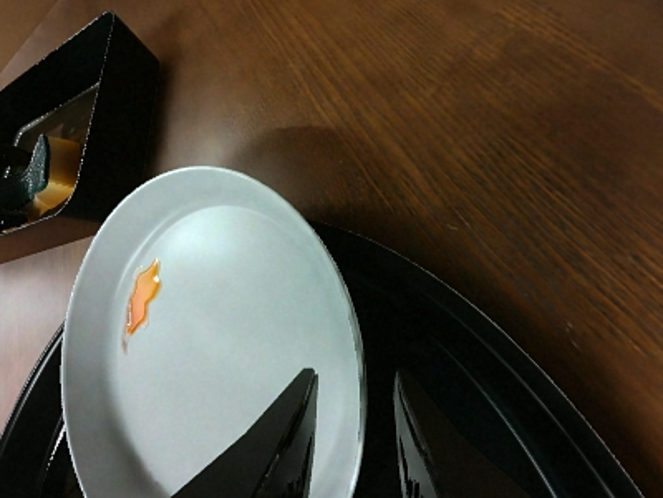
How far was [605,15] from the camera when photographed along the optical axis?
0.12 meters

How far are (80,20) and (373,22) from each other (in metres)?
0.47

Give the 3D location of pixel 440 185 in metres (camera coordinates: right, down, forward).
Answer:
(0.053, -0.031, 0.137)

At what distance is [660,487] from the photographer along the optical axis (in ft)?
0.27

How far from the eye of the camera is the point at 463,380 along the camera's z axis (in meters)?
0.11

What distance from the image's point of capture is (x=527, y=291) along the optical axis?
0.11 m

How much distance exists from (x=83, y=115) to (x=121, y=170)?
0.15 metres

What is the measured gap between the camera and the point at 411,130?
150 mm

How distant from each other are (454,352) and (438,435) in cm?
6.3

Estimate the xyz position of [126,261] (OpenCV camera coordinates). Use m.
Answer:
(-0.121, 0.007, 0.188)

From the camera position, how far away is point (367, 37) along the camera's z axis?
0.18m

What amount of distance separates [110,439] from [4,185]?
27.9 centimetres

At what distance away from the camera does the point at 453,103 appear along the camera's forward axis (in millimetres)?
142

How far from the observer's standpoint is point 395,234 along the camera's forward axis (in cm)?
14.2

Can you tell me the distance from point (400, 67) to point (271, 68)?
101 millimetres

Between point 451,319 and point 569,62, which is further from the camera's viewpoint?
point 569,62

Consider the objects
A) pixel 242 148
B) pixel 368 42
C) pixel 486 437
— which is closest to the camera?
pixel 486 437

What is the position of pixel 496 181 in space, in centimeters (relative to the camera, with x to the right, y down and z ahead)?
(7.4, -3.0, 12.5)

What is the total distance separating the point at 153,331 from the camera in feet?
0.58

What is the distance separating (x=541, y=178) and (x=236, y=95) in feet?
0.70

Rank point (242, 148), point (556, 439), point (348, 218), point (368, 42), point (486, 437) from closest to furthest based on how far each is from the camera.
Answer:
point (556, 439), point (486, 437), point (348, 218), point (368, 42), point (242, 148)

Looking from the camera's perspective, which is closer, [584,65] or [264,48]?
[584,65]

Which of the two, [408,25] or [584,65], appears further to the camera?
[408,25]
